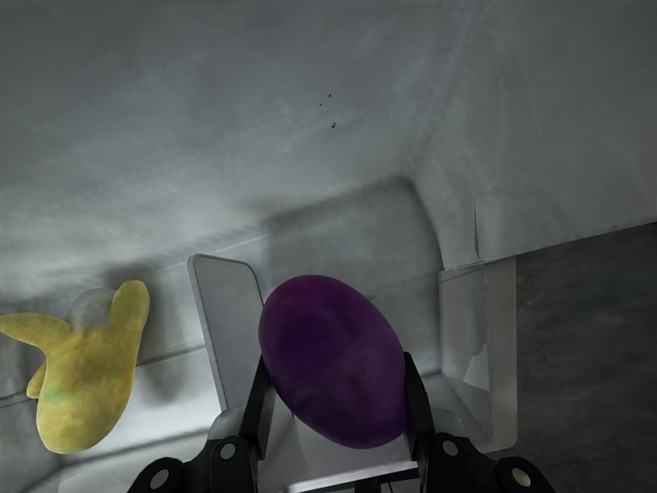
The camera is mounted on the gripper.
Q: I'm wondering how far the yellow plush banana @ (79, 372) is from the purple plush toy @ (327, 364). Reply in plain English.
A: roughly 206 millimetres
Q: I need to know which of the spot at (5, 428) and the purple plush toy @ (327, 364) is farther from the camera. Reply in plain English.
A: The spot at (5, 428) lies farther out.
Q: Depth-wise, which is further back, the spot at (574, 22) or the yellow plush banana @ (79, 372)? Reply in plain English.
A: That would be the yellow plush banana @ (79, 372).
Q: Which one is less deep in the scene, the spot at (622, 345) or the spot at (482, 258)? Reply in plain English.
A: Pretty sure it's the spot at (482, 258).
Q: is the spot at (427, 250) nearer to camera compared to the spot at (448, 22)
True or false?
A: false
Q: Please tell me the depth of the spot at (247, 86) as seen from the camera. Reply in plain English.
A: 96 millimetres or so.
